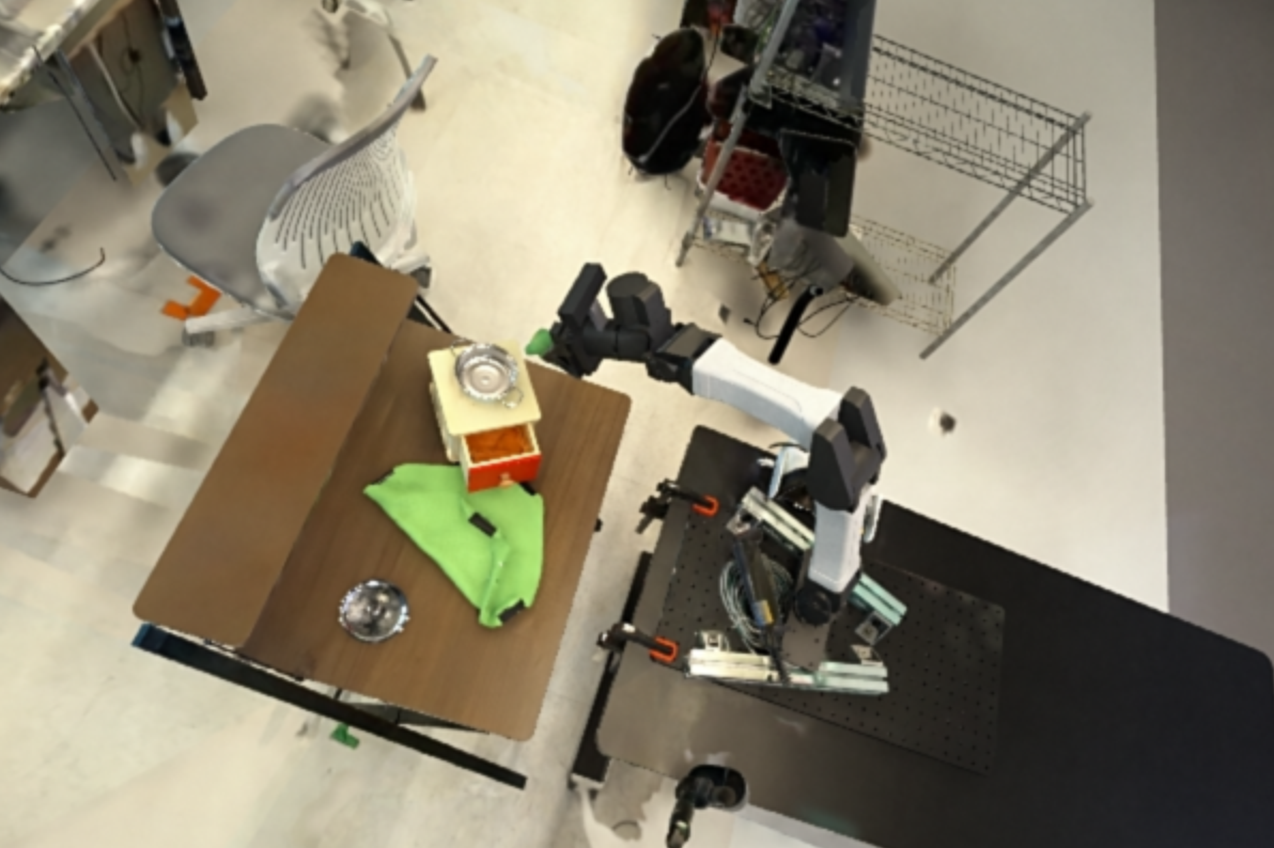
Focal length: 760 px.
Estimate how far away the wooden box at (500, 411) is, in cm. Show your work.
True span ≈ 16.6 cm
Endpoints: (440, 427), (536, 403)
Span in the image = √((536 - 440)² + (427 - 403)²) = 99 px
Depth = focal length × true span / span in the image = 760 × 16.6 / 99 = 127.4 cm
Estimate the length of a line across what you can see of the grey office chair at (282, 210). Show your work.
True span ≈ 54.8 cm
Endpoints: (158, 244), (412, 175)
Span in the image = √((412 - 158)² + (244 - 175)²) = 263 px
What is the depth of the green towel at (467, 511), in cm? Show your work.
True span ≈ 27.9 cm
Endpoints: (424, 463), (536, 588)
Span in the image = √((536 - 424)² + (588 - 463)²) = 168 px
Depth = focal length × true span / span in the image = 760 × 27.9 / 168 = 126.2 cm
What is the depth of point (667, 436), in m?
2.209
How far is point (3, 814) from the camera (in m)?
1.515
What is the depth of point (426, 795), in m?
1.708
